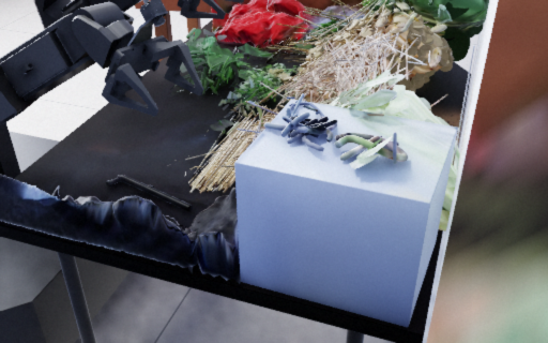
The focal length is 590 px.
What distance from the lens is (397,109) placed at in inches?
34.45

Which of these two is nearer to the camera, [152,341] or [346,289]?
[346,289]

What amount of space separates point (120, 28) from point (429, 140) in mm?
474

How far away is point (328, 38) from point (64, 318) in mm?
874

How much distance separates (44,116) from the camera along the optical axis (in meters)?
2.350

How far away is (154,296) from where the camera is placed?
5.072ft

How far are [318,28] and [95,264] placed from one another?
798 millimetres

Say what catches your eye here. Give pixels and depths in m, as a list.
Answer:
- black rod [135,182]: 1.047 m

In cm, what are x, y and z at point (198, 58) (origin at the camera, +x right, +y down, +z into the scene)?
(-17.9, -26.7, 140.5)

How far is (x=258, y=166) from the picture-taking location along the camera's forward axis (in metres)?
0.735

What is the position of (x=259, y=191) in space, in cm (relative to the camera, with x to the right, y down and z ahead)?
(-1.8, 2.5, 75.4)

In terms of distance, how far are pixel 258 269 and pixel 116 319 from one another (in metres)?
0.783

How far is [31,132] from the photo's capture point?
224.6 cm

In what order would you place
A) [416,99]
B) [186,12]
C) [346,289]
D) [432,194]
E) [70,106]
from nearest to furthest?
[432,194] < [346,289] < [416,99] < [186,12] < [70,106]

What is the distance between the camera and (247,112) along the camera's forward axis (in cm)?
128.6

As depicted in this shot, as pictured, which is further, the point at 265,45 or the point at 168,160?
the point at 265,45

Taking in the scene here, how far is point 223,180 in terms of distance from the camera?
1055 millimetres

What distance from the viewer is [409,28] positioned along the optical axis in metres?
1.209
